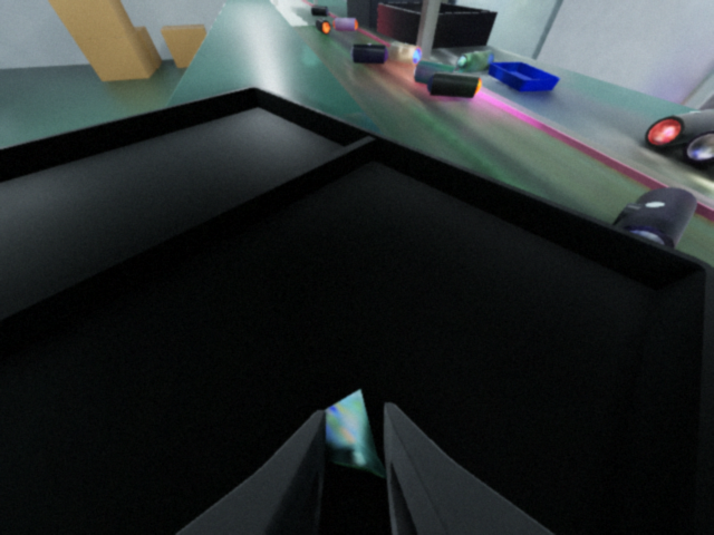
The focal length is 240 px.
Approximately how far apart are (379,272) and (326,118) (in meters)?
0.203

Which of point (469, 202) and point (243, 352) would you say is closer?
point (243, 352)

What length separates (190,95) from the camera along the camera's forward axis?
0.551 m

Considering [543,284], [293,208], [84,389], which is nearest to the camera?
[84,389]

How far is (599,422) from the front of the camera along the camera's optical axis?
0.102m

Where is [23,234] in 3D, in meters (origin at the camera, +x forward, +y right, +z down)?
(0.174, -0.244, -0.024)

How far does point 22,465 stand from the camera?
93mm

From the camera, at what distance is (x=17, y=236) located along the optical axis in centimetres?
17.2

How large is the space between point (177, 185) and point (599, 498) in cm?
32.3

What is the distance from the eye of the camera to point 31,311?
116 millimetres

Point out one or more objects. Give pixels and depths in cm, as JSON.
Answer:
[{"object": "pale green light", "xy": [475, 64], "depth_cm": 63.8}, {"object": "beige light", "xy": [404, 49], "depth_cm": 71.6}, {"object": "small shard", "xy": [348, 447], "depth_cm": 7.2}]

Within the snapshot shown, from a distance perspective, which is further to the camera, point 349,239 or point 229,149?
point 229,149

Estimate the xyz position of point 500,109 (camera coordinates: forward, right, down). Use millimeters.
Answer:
(502, 303, -334)

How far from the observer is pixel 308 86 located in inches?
23.48

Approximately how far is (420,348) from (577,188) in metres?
0.362

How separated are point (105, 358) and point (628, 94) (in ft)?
3.276

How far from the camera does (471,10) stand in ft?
3.120

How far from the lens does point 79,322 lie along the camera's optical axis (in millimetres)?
131
